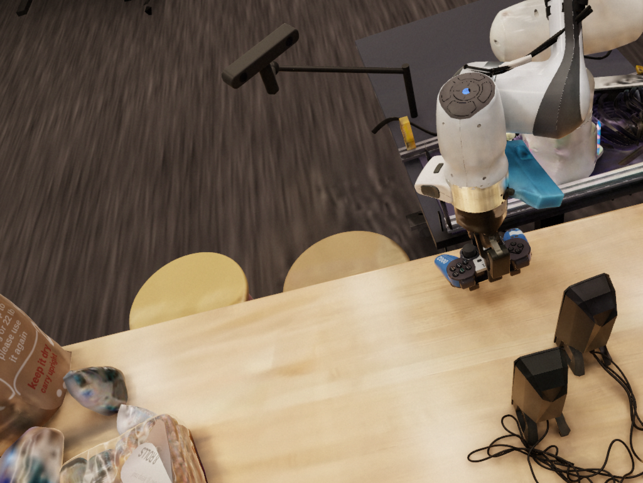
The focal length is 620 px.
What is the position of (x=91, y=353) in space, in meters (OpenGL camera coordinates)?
(-0.441, -0.214, -1.190)

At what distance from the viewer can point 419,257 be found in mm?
2362

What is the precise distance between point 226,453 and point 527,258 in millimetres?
566

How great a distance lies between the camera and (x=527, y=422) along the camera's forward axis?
865 millimetres

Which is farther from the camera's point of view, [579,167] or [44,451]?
[579,167]

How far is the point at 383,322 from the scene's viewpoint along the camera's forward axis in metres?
1.067

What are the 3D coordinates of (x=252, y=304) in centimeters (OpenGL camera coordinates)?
(-13.0, -11.8, -116.7)

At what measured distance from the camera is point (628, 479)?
2.667 feet

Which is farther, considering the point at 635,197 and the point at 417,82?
the point at 635,197

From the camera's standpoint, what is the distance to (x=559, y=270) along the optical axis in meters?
1.045

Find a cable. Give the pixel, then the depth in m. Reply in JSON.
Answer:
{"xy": [485, 459], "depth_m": 0.851}

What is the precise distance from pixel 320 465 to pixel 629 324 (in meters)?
0.518

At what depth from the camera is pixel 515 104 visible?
2.654 ft

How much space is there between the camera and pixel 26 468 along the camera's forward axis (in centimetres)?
96.5

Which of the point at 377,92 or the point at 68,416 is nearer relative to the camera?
the point at 68,416

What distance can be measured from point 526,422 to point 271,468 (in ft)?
1.259

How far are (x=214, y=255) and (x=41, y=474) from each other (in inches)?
33.25

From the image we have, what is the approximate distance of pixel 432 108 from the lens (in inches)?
62.08
